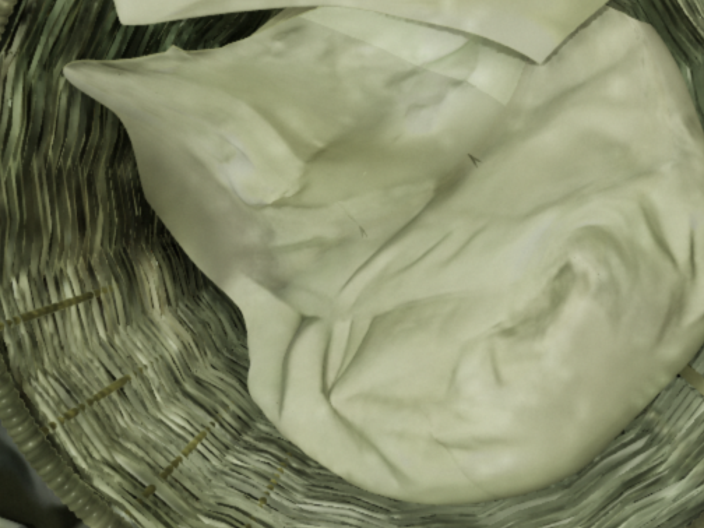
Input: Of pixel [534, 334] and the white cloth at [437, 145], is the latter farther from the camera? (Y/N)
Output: Y
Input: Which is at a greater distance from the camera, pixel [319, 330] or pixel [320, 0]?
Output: Pixel [319, 330]
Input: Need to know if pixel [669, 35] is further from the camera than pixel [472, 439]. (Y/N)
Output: Y
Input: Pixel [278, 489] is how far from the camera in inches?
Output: About 20in
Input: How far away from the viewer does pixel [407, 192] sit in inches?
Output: About 21in
